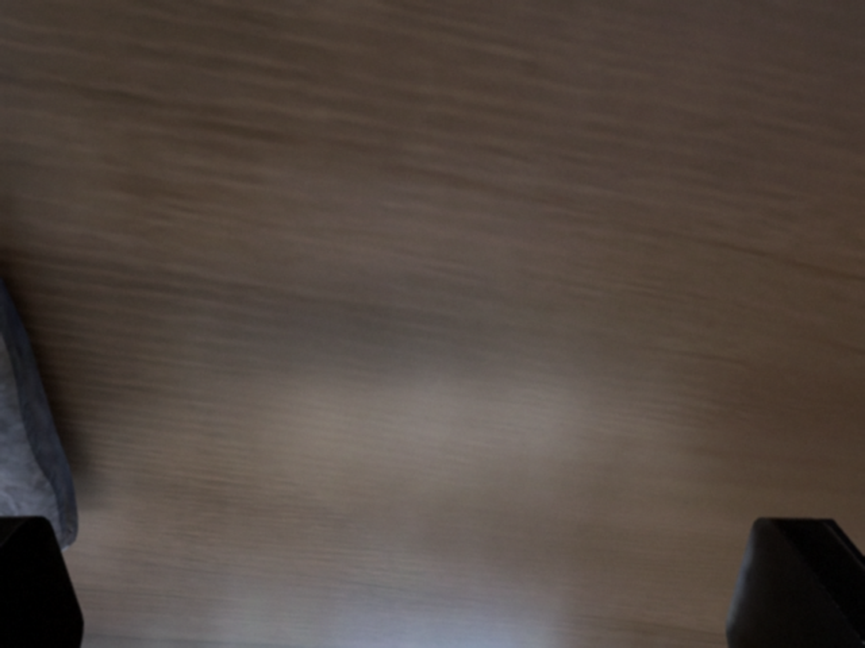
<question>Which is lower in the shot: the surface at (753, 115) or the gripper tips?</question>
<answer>the gripper tips</answer>
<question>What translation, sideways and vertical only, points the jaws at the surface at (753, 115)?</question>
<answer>right by 69 mm, up by 44 mm</answer>
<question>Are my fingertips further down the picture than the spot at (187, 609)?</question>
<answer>no</answer>
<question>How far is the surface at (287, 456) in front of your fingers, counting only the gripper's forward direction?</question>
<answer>86 mm</answer>
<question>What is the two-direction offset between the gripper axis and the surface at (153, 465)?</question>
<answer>left by 83 mm, down by 61 mm</answer>
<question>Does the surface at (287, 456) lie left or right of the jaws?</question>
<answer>left</answer>
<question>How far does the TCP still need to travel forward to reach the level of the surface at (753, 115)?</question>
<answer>66 mm</answer>
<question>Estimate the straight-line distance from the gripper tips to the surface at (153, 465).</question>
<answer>135 mm</answer>
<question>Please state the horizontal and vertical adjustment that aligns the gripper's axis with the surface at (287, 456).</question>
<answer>left by 41 mm, down by 58 mm</answer>
